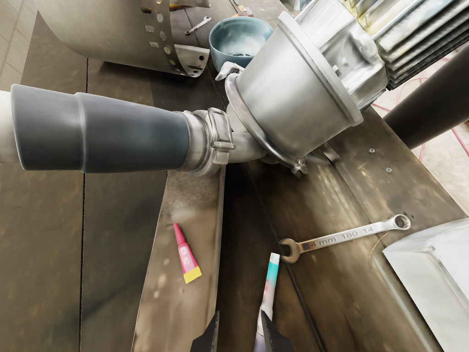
Query: Determine if the silver combination wrench seen at [339, 239] is positioned left of the end effector.
Result: no
Query: Looking at this frame, how far are the fingertips from the spot at pixel [248, 262]? (in centimeters) A rough figure will do. Just the number.
Result: 12
Query: How far is the silver combination wrench seen at [339, 239] from where the picture was taken? (in centimeters) A rough figure will do. Just the number.
Result: 25
Query: What's the remaining forward stroke to the spot at pixel [435, 250]? (in centimeters) A rough figure will do. Just the number.
Result: 11
Query: What vertical offset, in the gripper frame, lies between the silver combination wrench seen at [339, 239] and the gripper's approach axis? (in centimeters) A rough figure will do. Just the number. Count up as positive.
Result: 2
Query: Is the gripper going to be short of the spot at pixel [21, 276] even after moving 5 cm in the direction it points?
Result: yes
Query: In the end effector's frame, what is the left/right and up/down move toward the spot at pixel [435, 250]? (in centimeters) A rough figure will do. Just the number. Count right and up as positive.
Result: [30, 1]
Query: side-to-side offset of the spot at pixel [21, 276] from fingertips
(in centimeters) A rough figure will do. Just the number. Positive means right.
Result: -33
